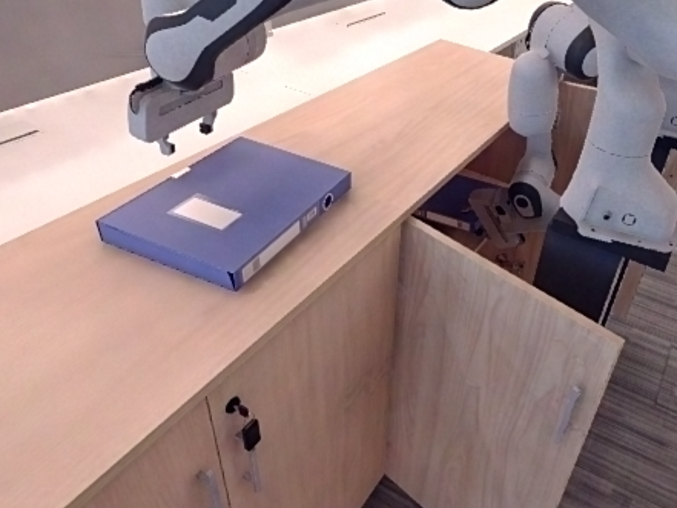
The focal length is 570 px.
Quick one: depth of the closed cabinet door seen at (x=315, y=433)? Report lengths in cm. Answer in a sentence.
The camera is separated from the closed cabinet door seen at (x=315, y=433) by 105.0 centimetres.

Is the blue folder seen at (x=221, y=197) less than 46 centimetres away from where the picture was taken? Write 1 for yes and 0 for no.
0

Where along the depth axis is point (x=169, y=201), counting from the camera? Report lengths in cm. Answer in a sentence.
Looking through the camera, point (x=169, y=201) is about 94.6 centimetres away.

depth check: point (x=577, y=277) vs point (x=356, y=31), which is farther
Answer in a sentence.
Of point (x=577, y=277) and point (x=356, y=31), the camera is farther from point (x=356, y=31).

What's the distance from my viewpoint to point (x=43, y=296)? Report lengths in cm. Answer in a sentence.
Point (x=43, y=296) has a depth from the camera of 84.4 centimetres.

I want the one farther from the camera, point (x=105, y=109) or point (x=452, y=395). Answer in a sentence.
Checking point (x=105, y=109) against point (x=452, y=395), the farther from the camera turns out to be point (x=105, y=109).

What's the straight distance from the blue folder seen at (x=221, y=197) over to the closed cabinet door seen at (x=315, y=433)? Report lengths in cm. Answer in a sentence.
As the crow flies, the blue folder seen at (x=221, y=197) to the closed cabinet door seen at (x=315, y=433) is 43.9 centimetres.

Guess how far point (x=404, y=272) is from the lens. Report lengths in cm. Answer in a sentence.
The camera depth at point (x=404, y=272) is 107.9 centimetres.

